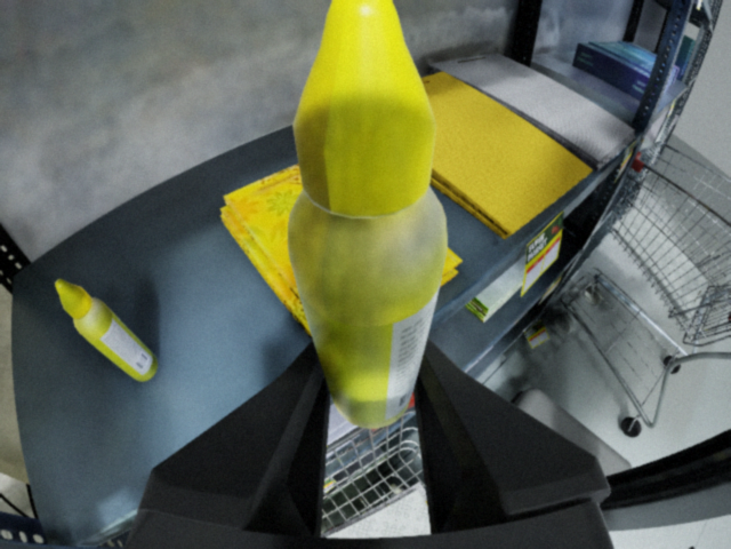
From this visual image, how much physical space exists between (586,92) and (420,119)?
0.915m

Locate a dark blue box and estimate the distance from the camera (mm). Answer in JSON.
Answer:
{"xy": [631, 74], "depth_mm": 626}

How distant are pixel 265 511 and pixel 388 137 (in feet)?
0.183

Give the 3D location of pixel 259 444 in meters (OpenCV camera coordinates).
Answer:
(-0.018, 0.029, 0.053)

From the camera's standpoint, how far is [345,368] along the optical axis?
76mm

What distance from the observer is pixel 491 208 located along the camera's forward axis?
35.0 centimetres

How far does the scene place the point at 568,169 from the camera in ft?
1.295

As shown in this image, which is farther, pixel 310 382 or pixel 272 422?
pixel 310 382

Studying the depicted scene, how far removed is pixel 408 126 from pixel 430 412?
0.085m

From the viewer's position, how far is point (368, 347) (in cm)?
6.5

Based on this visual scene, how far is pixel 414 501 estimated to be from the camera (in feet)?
1.584

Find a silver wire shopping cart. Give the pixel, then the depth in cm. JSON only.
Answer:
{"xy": [344, 439], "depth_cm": 32.9}

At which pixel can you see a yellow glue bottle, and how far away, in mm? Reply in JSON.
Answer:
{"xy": [371, 376], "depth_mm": 77}

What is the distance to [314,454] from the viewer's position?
9.1cm

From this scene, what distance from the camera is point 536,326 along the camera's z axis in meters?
1.238

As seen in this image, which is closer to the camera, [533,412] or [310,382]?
[310,382]

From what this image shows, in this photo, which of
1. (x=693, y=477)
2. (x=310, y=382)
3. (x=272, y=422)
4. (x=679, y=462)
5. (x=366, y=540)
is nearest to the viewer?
(x=366, y=540)

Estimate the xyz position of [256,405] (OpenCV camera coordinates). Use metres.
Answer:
(-0.022, 0.027, 0.066)

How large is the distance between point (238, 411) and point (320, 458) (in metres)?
0.039

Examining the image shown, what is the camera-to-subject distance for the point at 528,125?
447mm
